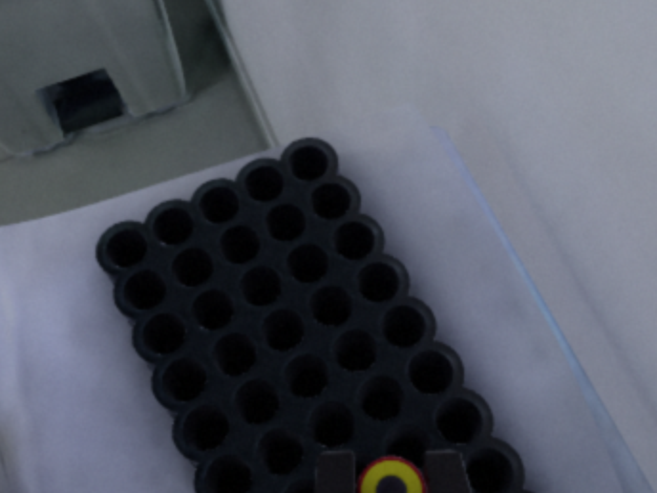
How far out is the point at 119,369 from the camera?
0.278 meters

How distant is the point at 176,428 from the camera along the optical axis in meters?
0.244

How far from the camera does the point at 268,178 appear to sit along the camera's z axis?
0.290 metres

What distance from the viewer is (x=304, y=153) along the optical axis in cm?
28.9

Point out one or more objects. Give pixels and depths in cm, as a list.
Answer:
- red capped tube [400, 490]: 16.2 cm

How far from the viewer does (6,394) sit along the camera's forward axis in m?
0.271

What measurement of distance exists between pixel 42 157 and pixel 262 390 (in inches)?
43.49

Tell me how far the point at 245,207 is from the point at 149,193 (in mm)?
54

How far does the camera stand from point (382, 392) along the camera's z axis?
263mm

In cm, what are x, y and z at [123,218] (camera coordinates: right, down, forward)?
(-8.1, -1.0, 30.5)

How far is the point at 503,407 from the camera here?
26.5 centimetres

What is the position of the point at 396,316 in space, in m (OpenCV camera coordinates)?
(0.024, 0.025, 0.265)

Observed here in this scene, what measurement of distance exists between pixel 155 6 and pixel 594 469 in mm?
942

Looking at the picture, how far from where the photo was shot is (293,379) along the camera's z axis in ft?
0.869
